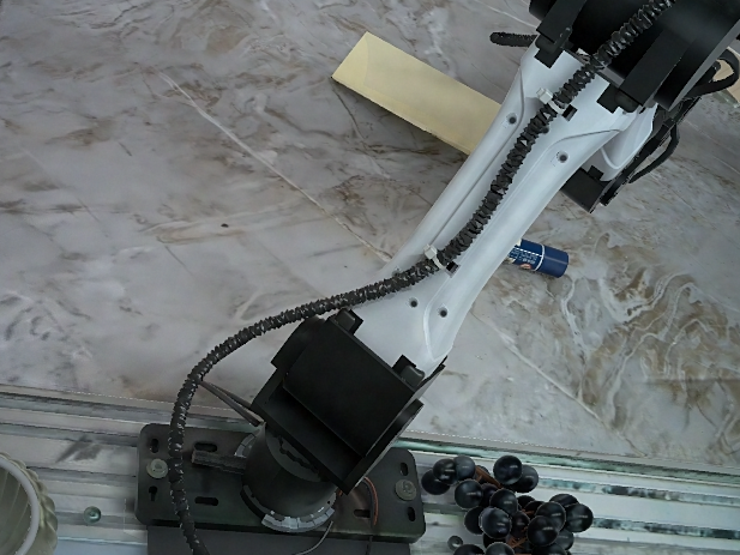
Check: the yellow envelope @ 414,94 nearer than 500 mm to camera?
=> No.
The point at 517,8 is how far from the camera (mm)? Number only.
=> 1222
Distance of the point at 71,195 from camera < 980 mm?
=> Yes.
